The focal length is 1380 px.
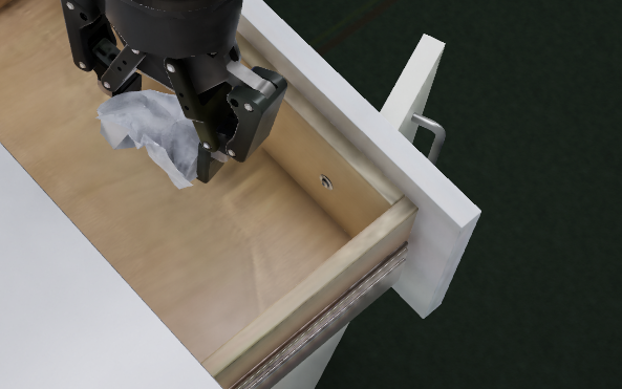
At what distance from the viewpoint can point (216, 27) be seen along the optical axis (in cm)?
72.7

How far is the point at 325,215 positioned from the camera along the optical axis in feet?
3.204

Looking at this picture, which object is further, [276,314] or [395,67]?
[395,67]

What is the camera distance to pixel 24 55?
3.328ft

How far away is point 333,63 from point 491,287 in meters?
0.370

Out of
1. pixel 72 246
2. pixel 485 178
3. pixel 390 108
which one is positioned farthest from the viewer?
pixel 485 178

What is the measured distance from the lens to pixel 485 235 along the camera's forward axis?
5.749 feet

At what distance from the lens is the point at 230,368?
0.838 metres

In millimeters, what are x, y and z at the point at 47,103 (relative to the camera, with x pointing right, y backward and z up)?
(-191, -998, 66)

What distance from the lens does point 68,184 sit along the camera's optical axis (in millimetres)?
971

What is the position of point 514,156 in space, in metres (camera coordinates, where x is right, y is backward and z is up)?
(0.265, -1.806, 0.049)

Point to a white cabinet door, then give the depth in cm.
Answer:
(414, 76), 107.9 cm

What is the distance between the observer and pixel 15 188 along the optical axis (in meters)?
0.792

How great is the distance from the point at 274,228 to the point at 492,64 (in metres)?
0.957

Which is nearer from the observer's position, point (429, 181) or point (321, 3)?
point (429, 181)

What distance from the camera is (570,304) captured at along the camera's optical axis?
1721 mm

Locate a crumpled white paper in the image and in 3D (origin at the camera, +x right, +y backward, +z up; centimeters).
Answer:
(163,123), at (-8.8, -82.0, 4.2)

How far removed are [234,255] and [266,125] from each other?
19.4 centimetres

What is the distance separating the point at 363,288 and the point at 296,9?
1.023 m
